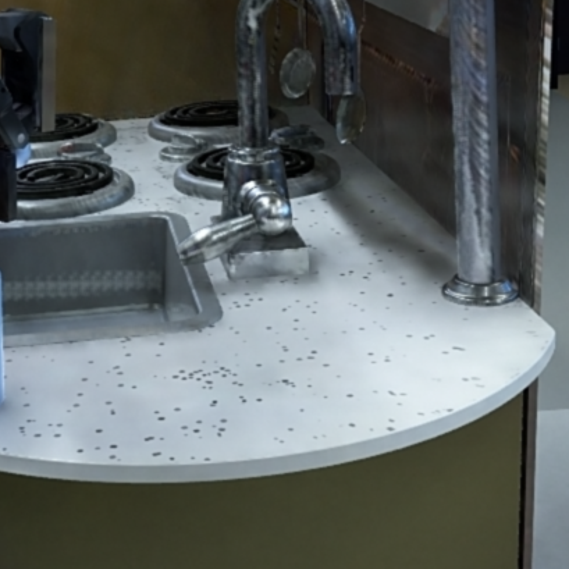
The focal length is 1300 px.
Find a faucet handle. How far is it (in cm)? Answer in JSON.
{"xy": [206, 242], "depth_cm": 80.0}
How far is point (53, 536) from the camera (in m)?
0.76
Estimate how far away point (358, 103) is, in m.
0.89
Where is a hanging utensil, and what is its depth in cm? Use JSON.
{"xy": [347, 116], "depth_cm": 90.2}
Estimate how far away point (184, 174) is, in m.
1.04
